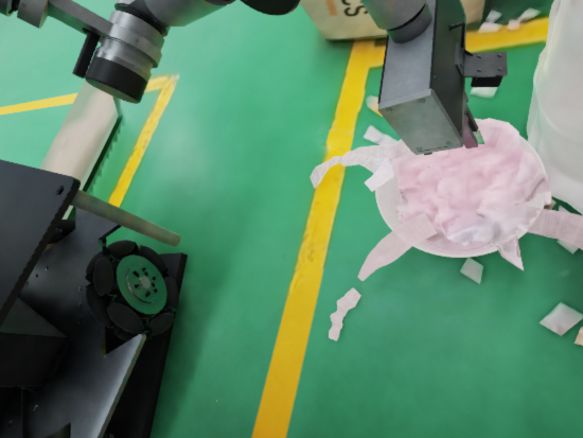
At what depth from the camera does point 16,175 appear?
0.43 meters

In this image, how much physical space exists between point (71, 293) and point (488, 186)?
26.26 inches

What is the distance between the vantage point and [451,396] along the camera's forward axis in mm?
431

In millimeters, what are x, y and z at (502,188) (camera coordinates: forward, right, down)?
(415, 254, -40)

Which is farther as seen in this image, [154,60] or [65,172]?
[65,172]

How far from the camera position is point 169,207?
30.46 inches

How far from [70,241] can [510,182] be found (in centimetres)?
73.1

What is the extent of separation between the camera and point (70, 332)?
0.54m

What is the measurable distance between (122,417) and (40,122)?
4.145 feet

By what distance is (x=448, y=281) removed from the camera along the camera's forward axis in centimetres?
47.2

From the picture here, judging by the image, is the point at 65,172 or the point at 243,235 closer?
the point at 243,235

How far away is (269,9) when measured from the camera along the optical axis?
0.19m

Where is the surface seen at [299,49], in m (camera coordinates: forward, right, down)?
(0.775, 0.017, -0.412)

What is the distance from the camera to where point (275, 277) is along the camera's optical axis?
23.18 inches

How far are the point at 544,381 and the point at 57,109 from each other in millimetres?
1632

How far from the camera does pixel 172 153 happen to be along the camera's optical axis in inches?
33.24

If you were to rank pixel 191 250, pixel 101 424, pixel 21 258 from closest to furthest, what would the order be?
pixel 21 258 → pixel 101 424 → pixel 191 250
